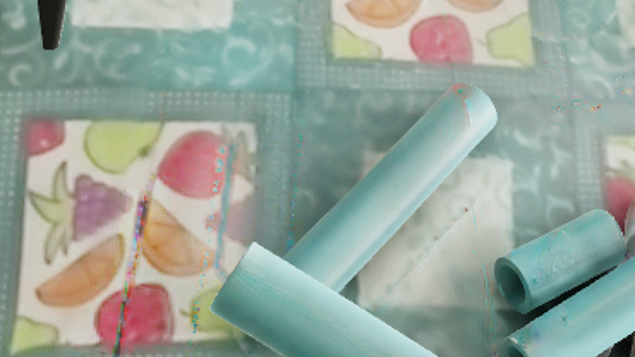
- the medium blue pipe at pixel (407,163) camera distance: 56.3 cm.
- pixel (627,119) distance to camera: 61.8 cm.
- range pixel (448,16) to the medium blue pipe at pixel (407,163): 8.7 cm.
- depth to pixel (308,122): 58.9 cm.
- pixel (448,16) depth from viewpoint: 62.6 cm.
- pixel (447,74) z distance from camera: 61.2 cm.
